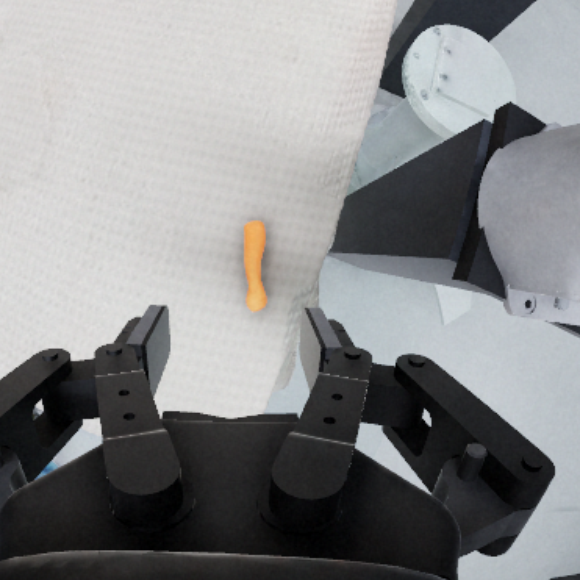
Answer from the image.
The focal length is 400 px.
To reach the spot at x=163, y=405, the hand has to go left.
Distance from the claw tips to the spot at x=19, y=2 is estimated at 418 mm.
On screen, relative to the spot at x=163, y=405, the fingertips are higher.
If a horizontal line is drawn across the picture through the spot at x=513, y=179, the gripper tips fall below it.
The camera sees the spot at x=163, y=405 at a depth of 330 mm.
